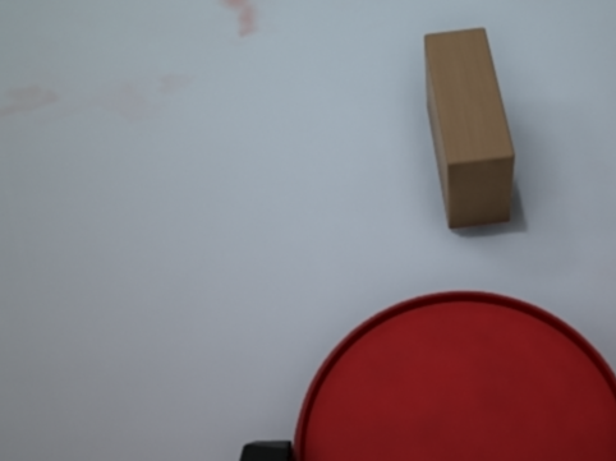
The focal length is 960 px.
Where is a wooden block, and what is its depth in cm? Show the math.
Pixel: (465, 125)
Edge pixels: (453, 30), (487, 224)
Span in the image = √((487 - 453)² + (224 - 30)²) = 197 px
Real span ≈ 5.3 cm
Distance from the camera = focal length × real span / span in the image = 960 × 5.3 / 197 = 25.8 cm
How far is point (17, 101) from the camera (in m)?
0.292
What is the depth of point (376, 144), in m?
0.277
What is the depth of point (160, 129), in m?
0.284
